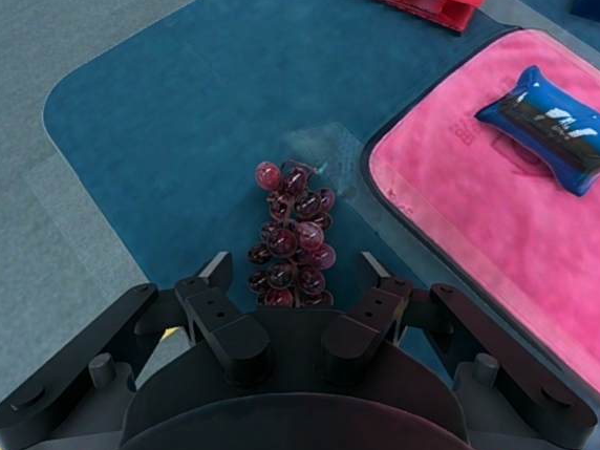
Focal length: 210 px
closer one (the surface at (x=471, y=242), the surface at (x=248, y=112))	surface at (x=471, y=242)
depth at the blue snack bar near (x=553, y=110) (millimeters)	183
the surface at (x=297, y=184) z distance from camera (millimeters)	164
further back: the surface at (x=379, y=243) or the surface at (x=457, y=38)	surface at (x=457, y=38)
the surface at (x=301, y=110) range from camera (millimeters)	226
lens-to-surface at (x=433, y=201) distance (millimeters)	194
